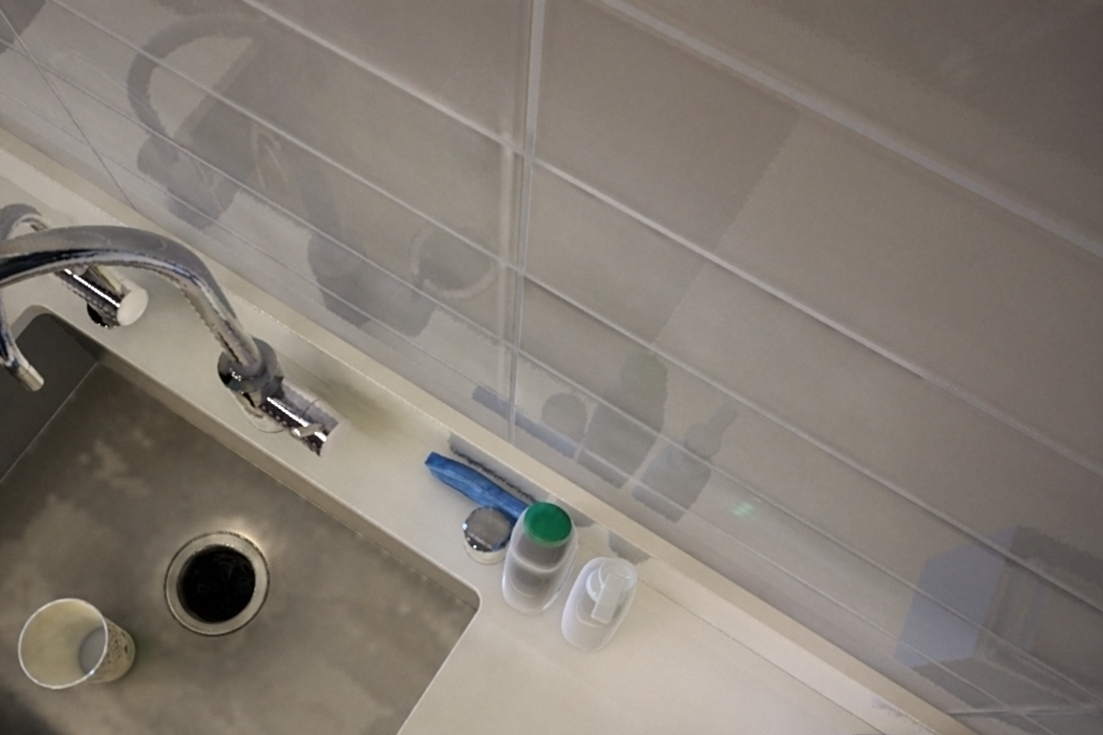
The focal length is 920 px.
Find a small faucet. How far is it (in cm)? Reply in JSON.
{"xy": [94, 285], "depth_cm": 84.9}
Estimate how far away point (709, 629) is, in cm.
83.5
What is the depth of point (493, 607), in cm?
84.5
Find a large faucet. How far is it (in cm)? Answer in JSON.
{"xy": [267, 389], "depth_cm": 79.9}
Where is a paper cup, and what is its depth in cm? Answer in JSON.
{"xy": [52, 650], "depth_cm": 95.5}
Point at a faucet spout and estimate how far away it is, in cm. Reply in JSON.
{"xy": [32, 381], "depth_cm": 75.3}
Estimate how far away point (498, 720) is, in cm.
81.8
